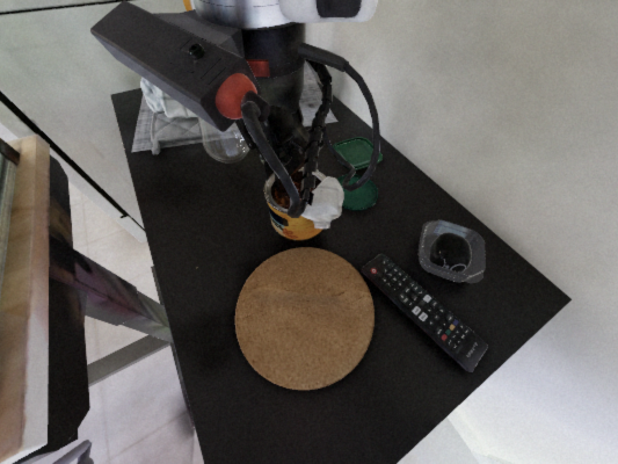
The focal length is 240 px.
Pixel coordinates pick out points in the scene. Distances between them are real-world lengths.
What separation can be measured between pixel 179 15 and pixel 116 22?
0.04m

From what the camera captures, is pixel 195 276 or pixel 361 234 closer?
pixel 195 276

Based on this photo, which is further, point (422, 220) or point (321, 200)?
point (422, 220)

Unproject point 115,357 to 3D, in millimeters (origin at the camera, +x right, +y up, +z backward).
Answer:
(-674, -438, -861)

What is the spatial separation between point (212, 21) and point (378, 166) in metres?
0.38

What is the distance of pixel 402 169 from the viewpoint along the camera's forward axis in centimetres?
47.6

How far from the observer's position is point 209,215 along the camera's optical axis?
1.363 feet

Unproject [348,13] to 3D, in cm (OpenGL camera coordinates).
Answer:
(2.7, 14.9, -16.3)

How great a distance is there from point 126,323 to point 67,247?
0.26 meters

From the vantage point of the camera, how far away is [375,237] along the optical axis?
0.39 metres

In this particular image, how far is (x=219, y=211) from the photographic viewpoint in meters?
0.42

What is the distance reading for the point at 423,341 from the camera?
0.998ft

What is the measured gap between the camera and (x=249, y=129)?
10.1cm

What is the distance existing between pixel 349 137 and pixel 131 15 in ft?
1.41

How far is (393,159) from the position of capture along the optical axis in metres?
0.49

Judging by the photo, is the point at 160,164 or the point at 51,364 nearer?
the point at 51,364

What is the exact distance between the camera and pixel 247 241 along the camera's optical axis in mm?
386
